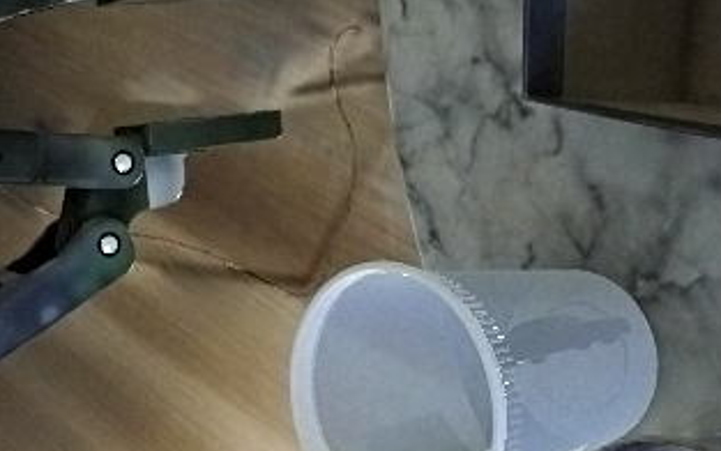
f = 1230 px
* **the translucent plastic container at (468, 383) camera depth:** 61.3 cm
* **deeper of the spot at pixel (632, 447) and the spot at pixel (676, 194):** the spot at pixel (676, 194)
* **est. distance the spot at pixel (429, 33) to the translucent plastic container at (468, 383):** 18.5 cm
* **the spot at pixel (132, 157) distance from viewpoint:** 27.9 cm
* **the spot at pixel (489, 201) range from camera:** 63.7 cm
